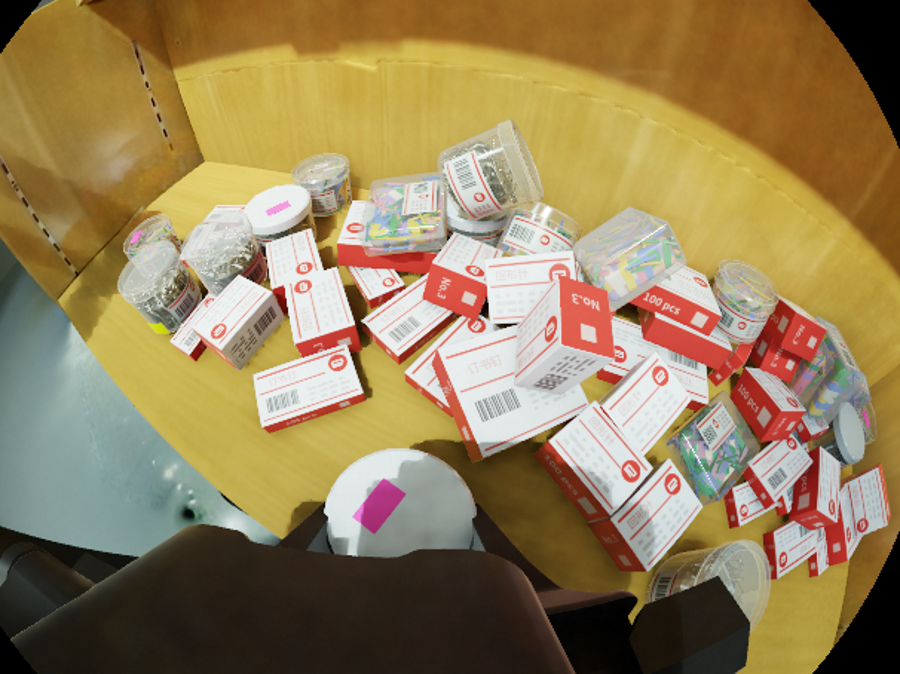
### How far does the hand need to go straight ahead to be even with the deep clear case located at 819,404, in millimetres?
15

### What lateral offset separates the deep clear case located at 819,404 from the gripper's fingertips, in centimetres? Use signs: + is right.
31

